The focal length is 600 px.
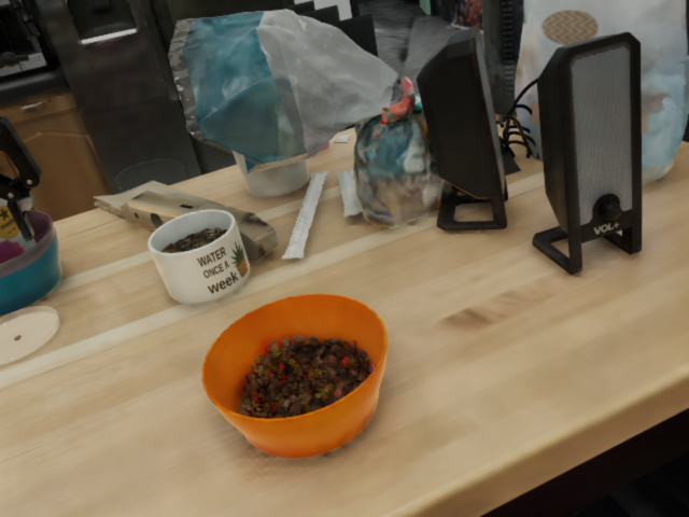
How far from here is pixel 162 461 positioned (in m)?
0.387

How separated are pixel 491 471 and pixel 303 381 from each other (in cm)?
13.4

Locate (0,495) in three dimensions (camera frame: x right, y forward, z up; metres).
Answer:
(-0.222, 0.387, -0.153)

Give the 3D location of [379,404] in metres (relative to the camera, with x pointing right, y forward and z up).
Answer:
(0.023, 0.396, -0.096)

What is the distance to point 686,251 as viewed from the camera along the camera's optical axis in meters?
0.477

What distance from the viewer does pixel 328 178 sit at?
0.728 m

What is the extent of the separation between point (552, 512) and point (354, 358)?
0.578 ft

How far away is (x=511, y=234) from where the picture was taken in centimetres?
54.6

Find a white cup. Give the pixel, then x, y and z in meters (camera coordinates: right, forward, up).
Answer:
(207, 262), at (-0.118, 0.517, -0.003)

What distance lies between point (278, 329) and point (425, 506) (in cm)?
16.5

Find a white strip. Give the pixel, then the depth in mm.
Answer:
[313,185], 681 mm

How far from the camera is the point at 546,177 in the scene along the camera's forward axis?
1.588 ft

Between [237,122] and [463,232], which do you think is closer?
[237,122]

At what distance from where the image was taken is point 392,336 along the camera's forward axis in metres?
0.453

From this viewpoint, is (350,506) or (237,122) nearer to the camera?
(350,506)

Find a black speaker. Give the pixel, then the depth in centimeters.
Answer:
(459, 148), 52.8 centimeters

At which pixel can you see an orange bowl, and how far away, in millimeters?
(309, 308), 435 millimeters

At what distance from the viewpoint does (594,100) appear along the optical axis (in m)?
0.422

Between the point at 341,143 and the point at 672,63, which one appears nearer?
the point at 672,63

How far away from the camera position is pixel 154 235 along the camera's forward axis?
0.549 meters

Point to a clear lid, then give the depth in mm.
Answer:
(36, 323), 558 mm

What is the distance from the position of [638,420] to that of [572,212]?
15.6cm
